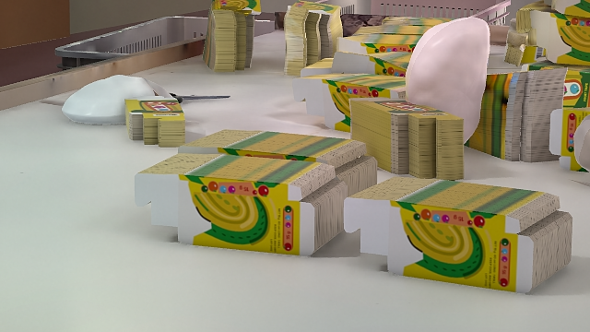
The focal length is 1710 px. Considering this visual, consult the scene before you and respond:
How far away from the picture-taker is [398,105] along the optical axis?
2108 millimetres

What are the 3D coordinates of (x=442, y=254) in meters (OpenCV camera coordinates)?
(0.136, 0.081, 1.580)

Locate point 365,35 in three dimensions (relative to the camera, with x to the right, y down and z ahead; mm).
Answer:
(114, -211, 2772)

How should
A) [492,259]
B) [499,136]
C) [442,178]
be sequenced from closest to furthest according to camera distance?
[492,259] → [442,178] → [499,136]

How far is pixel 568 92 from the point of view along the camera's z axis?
2.411m

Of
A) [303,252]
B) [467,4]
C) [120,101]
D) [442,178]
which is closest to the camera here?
[303,252]

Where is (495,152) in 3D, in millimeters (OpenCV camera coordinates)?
(254, -17, 2164)

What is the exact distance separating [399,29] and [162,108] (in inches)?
27.44

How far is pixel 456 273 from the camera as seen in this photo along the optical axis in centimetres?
157.6

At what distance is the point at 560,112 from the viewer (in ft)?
6.821

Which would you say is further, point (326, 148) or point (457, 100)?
point (457, 100)

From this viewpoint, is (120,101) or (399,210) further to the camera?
(120,101)

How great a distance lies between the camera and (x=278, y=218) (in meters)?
1.667

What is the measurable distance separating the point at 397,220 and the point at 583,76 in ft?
2.873

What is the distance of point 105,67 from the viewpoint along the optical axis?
270.1 centimetres

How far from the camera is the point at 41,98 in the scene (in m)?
2.528

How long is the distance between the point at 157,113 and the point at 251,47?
0.647 meters

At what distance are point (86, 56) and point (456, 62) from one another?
1.272 metres

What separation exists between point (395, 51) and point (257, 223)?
1.057 meters

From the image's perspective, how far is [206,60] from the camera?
2894mm

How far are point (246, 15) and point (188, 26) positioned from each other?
0.982m

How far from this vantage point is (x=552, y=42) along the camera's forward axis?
7.979 ft

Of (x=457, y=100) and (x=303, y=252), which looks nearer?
(x=303, y=252)
